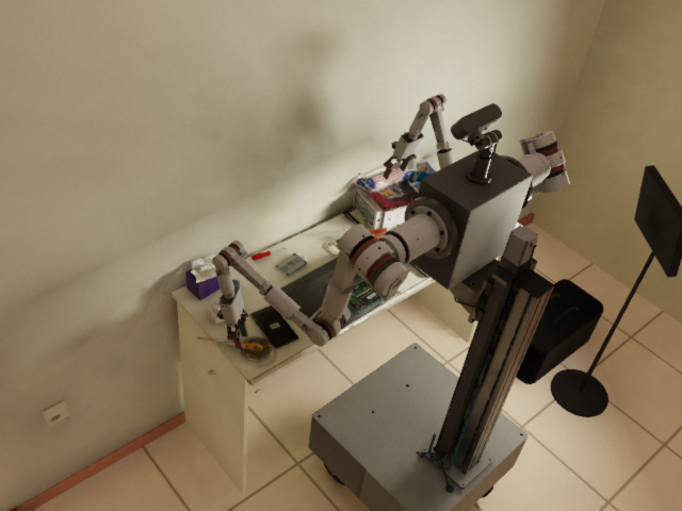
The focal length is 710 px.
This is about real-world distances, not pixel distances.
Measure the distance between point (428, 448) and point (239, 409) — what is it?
25.62 inches

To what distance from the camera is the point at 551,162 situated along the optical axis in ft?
6.855

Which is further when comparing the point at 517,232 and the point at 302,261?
the point at 302,261

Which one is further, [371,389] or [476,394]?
[371,389]

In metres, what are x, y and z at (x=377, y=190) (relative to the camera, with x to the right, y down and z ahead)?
(0.145, -0.258, 2.795)

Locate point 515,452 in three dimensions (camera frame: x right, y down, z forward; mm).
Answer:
(626, 711, 2555)

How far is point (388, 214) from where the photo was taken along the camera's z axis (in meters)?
2.737

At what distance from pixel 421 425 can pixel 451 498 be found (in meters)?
0.291

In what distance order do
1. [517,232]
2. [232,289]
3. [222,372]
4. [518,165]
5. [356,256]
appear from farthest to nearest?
[222,372]
[232,289]
[518,165]
[517,232]
[356,256]

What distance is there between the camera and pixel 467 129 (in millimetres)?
1739

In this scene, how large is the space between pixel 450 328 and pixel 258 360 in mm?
1470

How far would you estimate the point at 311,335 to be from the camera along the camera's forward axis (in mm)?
2011

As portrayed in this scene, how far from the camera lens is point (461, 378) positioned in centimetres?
214.7

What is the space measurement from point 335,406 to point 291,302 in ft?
2.302

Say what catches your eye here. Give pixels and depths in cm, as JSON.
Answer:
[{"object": "grey bracket plate", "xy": [287, 270], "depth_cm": 254.1}, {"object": "black laptop battery", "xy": [274, 333], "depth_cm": 229.9}, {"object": "purple box", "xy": [209, 286], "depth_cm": 239.6}]

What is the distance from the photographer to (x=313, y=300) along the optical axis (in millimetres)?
2420

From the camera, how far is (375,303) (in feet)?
8.029

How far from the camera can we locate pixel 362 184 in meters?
2.766
